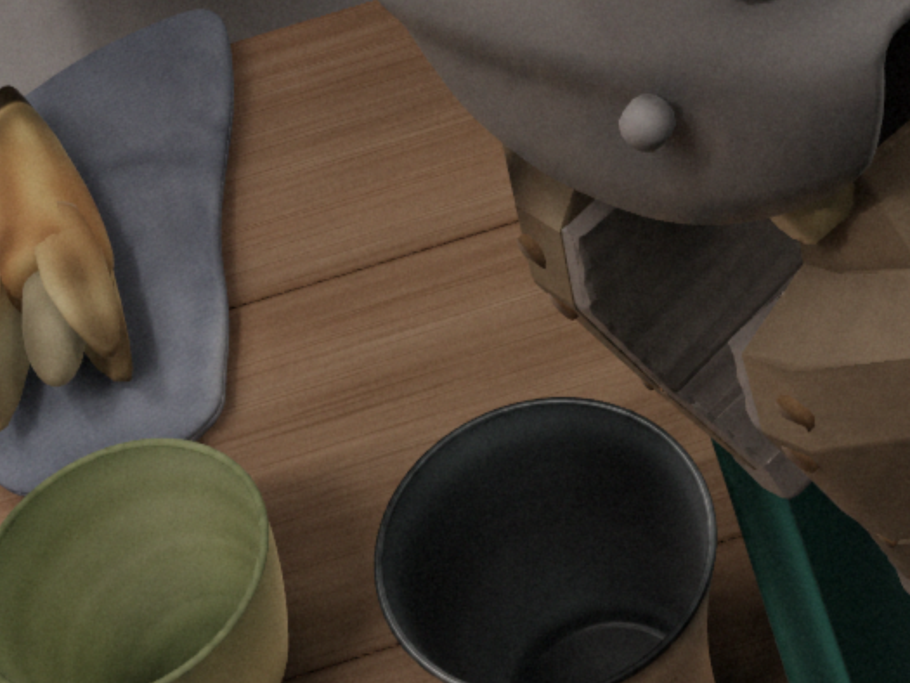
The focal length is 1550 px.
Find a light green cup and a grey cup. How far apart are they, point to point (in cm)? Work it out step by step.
Light green cup: at (184, 553), depth ≈ 46.0 cm
Grey cup: at (517, 574), depth ≈ 41.1 cm
Gap across the image ≈ 10.2 cm
Depth gap = 46.0 - 41.1 = 4.9 cm
Straight-line distance = √(gap across the image² + depth gap²) = √(10.2² + 4.9²) = 11.3 cm
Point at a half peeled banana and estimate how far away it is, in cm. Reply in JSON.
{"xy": [45, 295], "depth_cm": 51.4}
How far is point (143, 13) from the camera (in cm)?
86.1
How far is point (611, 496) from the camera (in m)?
0.39
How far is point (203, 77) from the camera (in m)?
0.61
